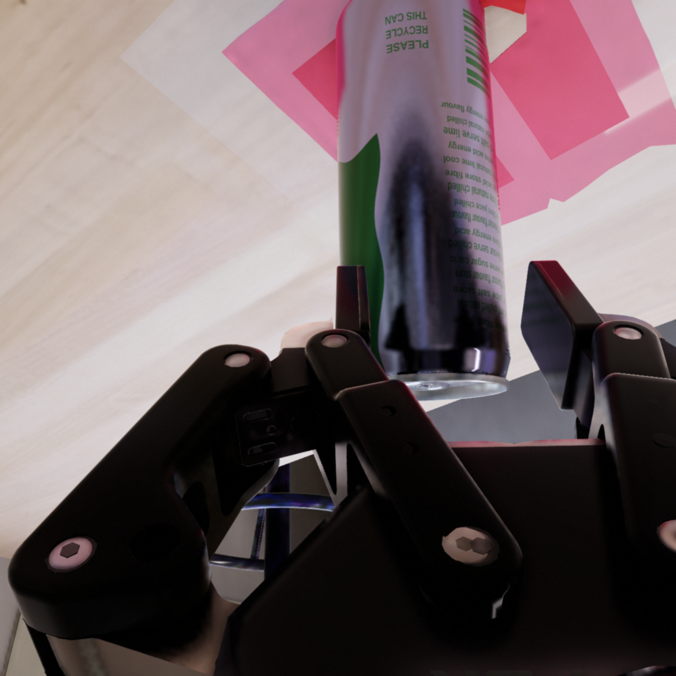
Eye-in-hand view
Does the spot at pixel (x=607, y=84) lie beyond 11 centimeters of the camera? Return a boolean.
true
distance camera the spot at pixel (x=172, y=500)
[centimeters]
8.5 centimeters
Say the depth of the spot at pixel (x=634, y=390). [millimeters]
98 millimeters
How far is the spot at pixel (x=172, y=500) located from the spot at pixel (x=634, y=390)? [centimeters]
7.1 centimeters
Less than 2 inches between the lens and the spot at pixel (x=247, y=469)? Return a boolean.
false
